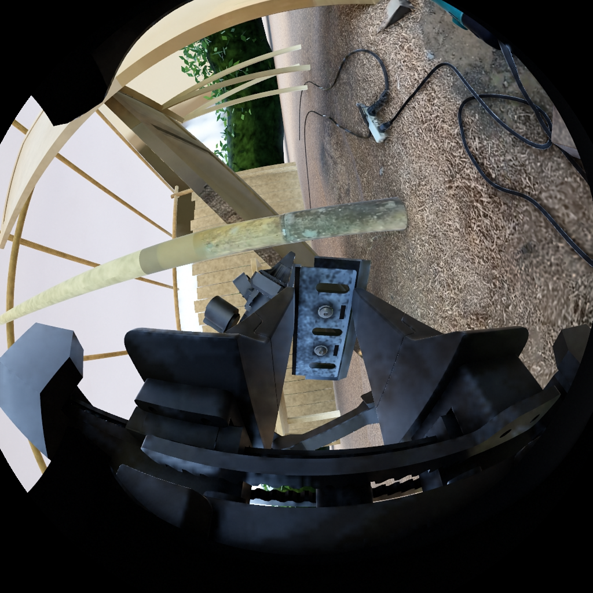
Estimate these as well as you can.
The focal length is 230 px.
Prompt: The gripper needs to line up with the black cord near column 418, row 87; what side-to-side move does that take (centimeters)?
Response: right: 19.2 centimeters

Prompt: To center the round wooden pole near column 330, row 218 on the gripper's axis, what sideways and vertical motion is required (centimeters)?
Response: right: 5.3 centimeters / down: 2.8 centimeters

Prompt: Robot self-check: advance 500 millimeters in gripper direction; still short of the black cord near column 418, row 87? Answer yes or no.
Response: no

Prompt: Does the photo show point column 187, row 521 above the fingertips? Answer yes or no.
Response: no

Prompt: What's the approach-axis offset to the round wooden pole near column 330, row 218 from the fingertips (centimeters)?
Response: about 41.2 centimeters

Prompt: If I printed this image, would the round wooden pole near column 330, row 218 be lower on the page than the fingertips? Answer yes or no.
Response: no

